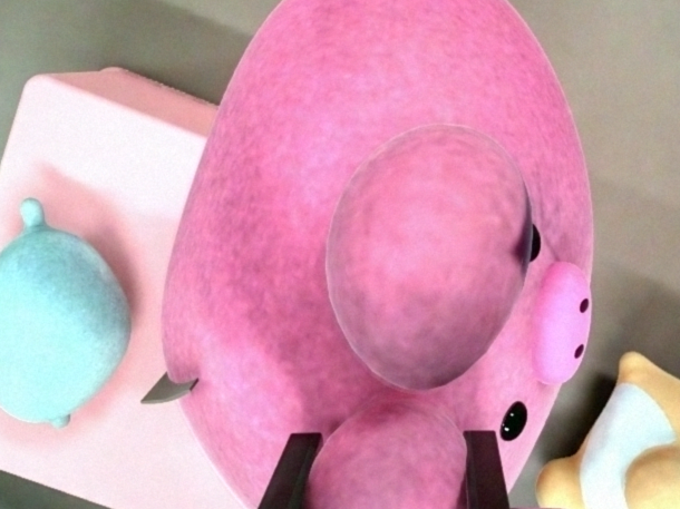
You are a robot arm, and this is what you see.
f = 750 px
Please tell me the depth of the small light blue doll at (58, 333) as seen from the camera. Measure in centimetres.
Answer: 34.7 centimetres.
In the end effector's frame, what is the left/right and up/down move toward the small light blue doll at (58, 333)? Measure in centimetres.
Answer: 16.4 centimetres to the left, 2.1 centimetres down.
